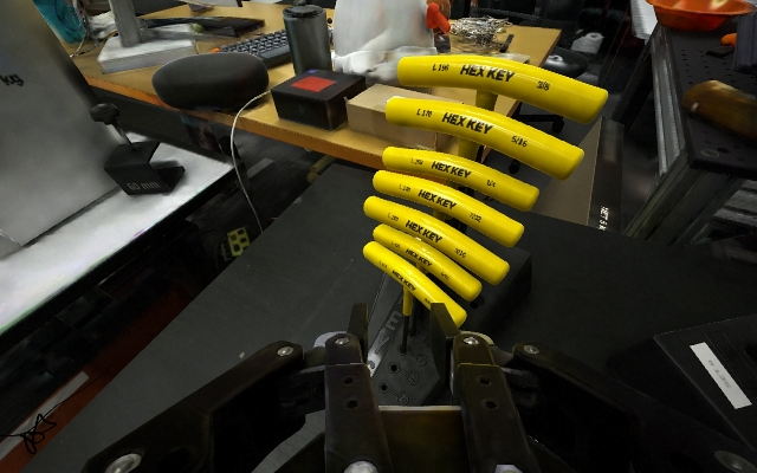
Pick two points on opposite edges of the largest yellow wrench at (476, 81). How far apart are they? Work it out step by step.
Actual span ≈ 12.7 cm
Opposite edges: (397, 70), (606, 100)
Apparent span = √((606 − 397)² + (100 − 70)²) = 211 px
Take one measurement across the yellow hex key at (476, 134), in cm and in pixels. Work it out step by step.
Actual span ≈ 12.7 cm
Opposite edges: (385, 106), (577, 165)
Apparent span = √((577 − 385)² + (165 − 106)²) = 201 px
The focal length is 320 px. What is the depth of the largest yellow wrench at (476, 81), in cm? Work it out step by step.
Distance = focal length × actual span / apparent span = 320 × 12.7 / 211 = 19.3 cm
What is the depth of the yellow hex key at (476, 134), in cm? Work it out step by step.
Distance = focal length × actual span / apparent span = 320 × 12.7 / 201 = 20.2 cm
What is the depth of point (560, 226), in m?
0.390
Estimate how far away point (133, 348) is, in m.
1.110
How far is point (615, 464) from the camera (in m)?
0.085
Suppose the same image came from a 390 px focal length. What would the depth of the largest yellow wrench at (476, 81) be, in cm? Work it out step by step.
Distance = focal length × actual span / apparent span = 390 × 12.7 / 211 = 23.5 cm
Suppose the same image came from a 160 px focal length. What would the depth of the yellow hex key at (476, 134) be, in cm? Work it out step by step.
Distance = focal length × actual span / apparent span = 160 × 12.7 / 201 = 10.1 cm
